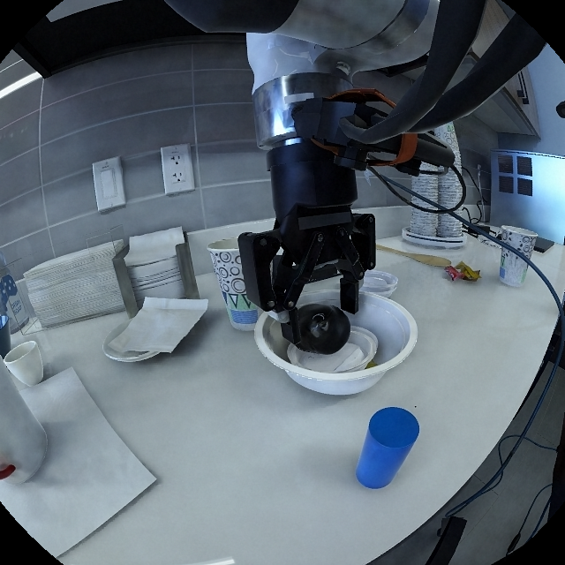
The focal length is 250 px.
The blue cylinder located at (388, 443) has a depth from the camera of 3.9in.
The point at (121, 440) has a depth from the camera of 6.1in.
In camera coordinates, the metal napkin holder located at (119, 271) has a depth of 13.7in.
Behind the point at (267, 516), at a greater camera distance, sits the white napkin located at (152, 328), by 8.2in.
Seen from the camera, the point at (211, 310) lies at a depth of 15.4in.
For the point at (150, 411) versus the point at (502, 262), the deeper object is the point at (502, 262).
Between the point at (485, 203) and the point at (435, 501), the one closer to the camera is the point at (435, 501).
